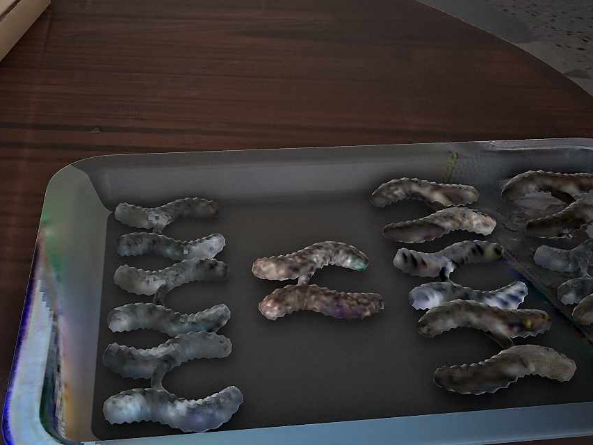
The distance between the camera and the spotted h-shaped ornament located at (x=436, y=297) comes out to 35.9 cm.
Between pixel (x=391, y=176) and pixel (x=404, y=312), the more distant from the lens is pixel (x=391, y=176).
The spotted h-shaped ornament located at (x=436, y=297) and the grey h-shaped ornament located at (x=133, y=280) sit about 12.9 cm from each other.
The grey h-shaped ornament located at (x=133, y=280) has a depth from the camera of 36.2 cm.
